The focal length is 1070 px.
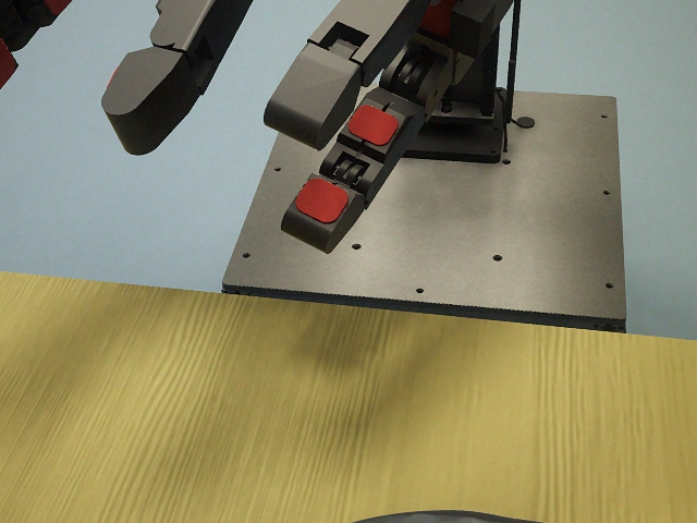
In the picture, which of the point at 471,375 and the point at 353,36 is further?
the point at 471,375

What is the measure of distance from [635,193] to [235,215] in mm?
814

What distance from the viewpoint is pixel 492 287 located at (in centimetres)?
135.7

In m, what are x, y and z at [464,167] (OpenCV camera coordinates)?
(0.169, -0.137, 1.557)

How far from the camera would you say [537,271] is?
137.7 centimetres

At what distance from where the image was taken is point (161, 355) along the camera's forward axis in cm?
82.3

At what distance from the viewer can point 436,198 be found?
1502 millimetres

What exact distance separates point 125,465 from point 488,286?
710 mm

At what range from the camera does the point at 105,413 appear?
0.780 meters

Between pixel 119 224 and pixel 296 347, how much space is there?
4.584ft

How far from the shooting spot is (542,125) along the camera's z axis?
5.357ft

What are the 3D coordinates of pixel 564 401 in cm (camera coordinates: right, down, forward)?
(15.7, 10.2, 77.4)

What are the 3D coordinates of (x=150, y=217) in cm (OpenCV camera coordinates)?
(-40.1, -9.0, 216.6)

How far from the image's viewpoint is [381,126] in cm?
78.5

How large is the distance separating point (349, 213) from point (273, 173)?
2.643ft

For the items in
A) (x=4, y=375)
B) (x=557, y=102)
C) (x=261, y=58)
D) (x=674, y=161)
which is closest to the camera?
(x=4, y=375)

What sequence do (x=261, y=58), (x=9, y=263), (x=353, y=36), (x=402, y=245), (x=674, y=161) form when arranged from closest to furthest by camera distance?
(x=353, y=36) < (x=402, y=245) < (x=9, y=263) < (x=674, y=161) < (x=261, y=58)

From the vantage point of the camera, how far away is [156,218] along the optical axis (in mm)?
2163

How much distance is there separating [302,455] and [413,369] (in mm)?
114

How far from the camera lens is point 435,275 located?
1.378 meters

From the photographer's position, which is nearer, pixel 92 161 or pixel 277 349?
pixel 277 349

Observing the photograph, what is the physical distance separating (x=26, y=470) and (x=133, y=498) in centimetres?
8.3

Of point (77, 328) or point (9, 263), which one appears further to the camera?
point (9, 263)
